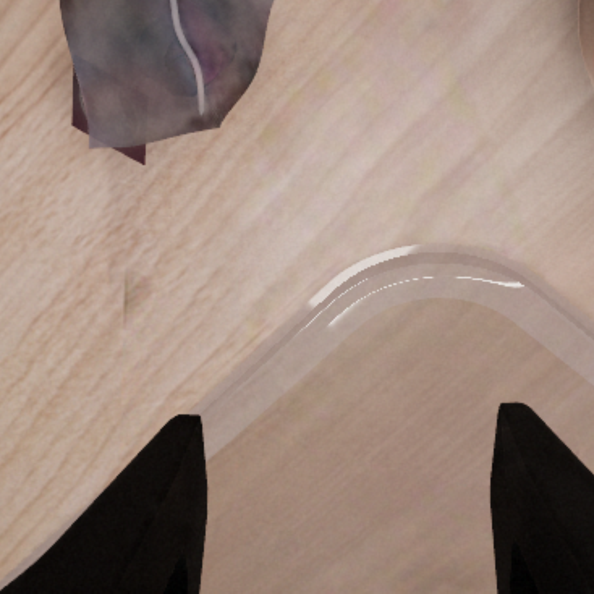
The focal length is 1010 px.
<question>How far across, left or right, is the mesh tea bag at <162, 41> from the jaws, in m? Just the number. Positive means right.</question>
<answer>-0.040</answer>
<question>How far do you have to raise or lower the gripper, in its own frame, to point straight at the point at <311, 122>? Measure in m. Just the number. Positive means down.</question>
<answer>0.025</answer>
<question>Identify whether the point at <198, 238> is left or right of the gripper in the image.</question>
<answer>left</answer>
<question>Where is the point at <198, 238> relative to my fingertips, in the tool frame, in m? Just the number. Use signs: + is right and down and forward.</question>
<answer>-0.041, 0.060, 0.140</answer>
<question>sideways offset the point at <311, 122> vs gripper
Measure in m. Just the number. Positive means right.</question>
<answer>-0.010</answer>
